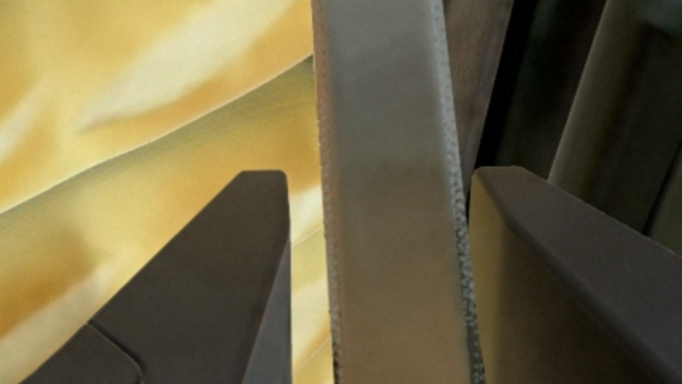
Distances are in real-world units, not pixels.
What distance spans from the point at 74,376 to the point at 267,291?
0.017 metres

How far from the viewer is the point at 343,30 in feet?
0.342

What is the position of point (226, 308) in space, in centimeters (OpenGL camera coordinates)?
(-0.7, -0.7, -7.7)

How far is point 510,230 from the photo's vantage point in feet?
0.304

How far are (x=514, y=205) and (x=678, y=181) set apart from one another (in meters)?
0.267

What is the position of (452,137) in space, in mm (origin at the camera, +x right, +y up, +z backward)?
(9, 4, -101)

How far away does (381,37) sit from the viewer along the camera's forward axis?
104 mm

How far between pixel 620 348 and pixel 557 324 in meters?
0.010

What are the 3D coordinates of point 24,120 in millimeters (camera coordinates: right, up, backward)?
(-78, 17, -293)

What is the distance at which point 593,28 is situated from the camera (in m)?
0.520

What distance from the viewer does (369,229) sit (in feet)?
0.323

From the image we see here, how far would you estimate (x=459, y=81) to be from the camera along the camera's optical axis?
0.503 m

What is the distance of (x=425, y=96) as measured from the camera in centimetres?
10.2

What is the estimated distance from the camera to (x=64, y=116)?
0.992 ft

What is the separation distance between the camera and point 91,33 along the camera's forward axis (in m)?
0.300
